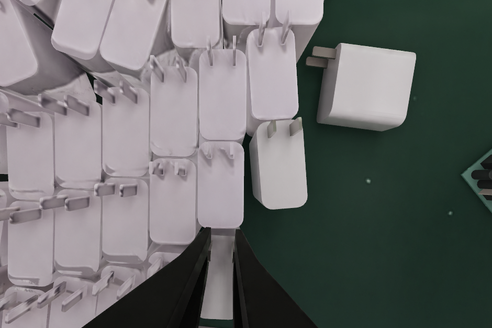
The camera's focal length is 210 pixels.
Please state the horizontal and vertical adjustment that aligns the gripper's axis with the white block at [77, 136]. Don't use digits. left: eighty-five millimetres, up: forty-seven millimetres
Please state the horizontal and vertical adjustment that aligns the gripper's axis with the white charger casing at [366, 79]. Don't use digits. right: ninety-three millimetres, up: seventy-four millimetres
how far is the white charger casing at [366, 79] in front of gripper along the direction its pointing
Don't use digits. seventy-four millimetres
